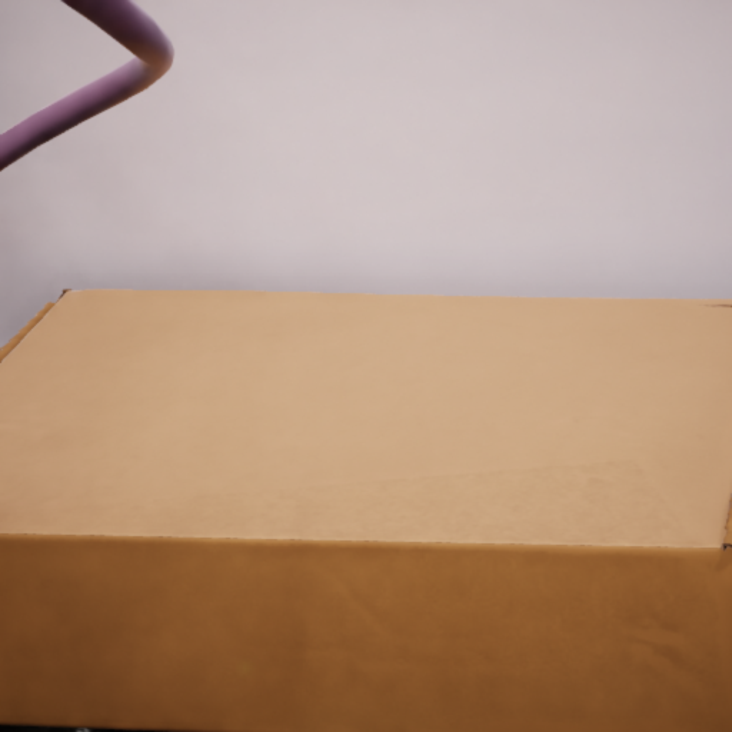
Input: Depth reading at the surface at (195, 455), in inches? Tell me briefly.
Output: About 25.9 inches.
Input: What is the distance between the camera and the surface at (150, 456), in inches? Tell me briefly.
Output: 26.0 inches from the camera.
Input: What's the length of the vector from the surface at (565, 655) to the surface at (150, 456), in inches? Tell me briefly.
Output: About 5.7 inches apart.
